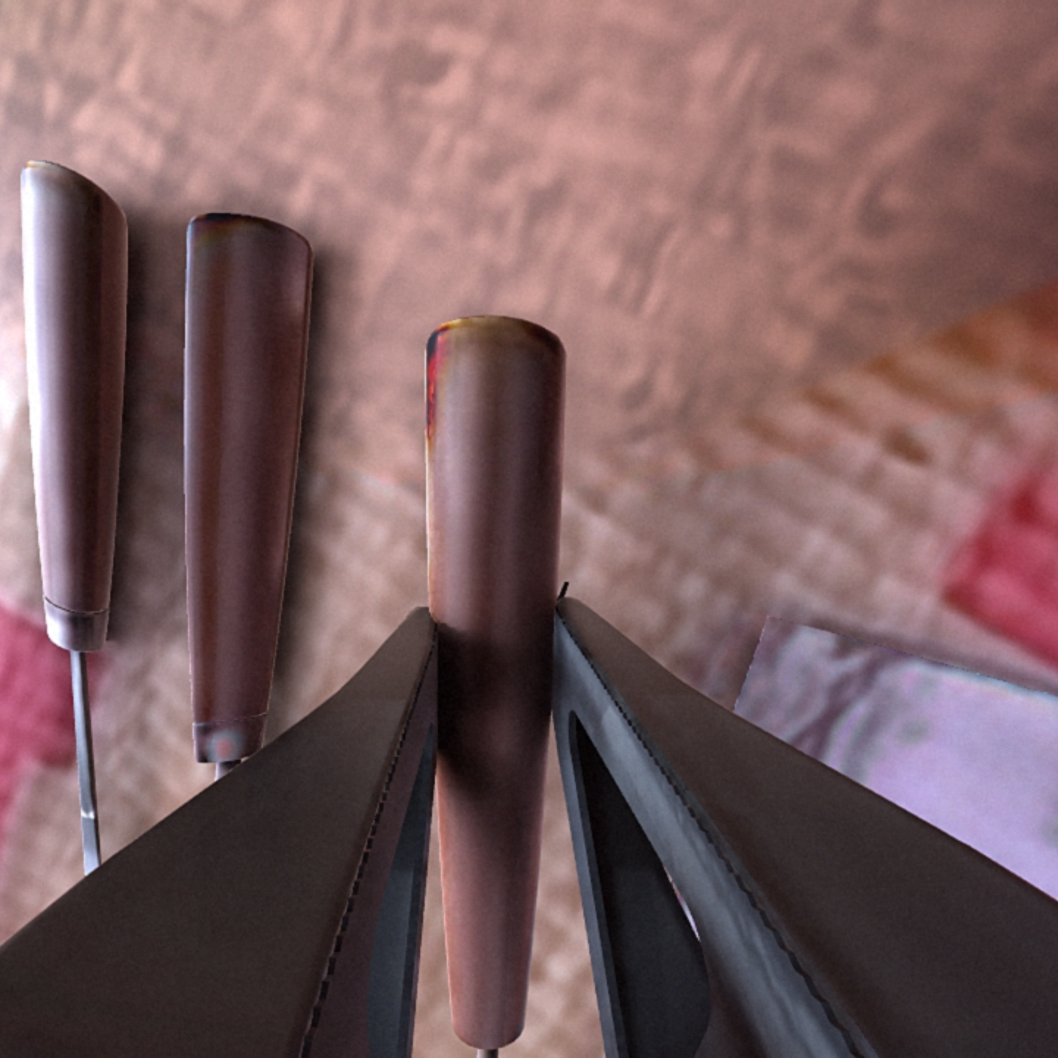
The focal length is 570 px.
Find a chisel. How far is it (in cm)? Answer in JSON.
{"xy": [523, 397], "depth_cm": 7.8}
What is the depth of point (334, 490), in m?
0.127
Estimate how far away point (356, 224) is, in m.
0.120
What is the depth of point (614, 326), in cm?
11.1
